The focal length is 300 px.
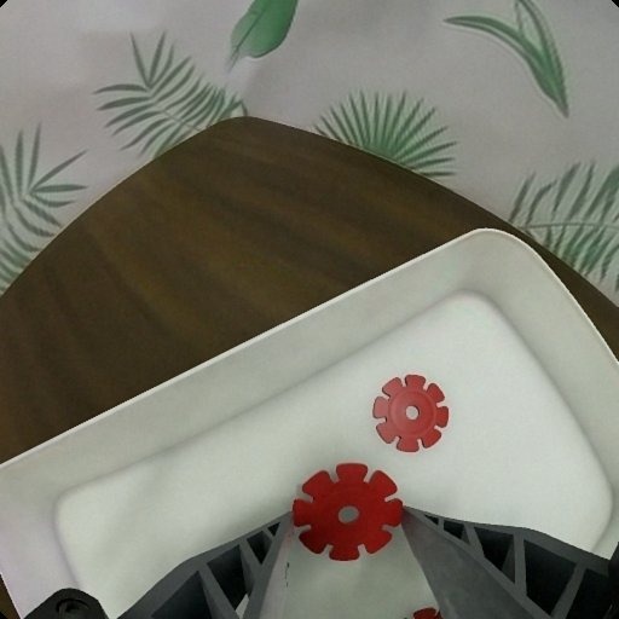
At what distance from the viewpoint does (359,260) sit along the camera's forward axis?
6.01 inches

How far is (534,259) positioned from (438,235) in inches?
2.59

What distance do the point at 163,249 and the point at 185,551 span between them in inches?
6.08

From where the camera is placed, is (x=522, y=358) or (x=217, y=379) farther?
(x=522, y=358)

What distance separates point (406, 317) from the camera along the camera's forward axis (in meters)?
0.126

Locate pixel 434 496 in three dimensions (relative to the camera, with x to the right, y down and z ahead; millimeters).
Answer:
(48, 72, 93)

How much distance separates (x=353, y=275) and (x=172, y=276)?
0.315ft

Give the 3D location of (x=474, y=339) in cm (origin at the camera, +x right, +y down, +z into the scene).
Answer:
(7.8, 1.4, 12.6)

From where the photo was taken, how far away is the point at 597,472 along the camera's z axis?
0.086 m

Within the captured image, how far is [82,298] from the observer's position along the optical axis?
0.465 feet

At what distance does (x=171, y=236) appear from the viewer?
163mm

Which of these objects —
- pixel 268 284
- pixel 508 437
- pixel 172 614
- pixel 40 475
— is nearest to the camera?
pixel 172 614

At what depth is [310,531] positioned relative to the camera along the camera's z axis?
68 millimetres

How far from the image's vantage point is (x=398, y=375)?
119mm

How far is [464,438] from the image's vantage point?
0.340 feet

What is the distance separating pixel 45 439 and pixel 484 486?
8.15 inches

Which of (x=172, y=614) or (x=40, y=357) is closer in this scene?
(x=172, y=614)

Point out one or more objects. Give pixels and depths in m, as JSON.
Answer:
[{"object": "red snowflake block", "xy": [322, 502], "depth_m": 0.071}]
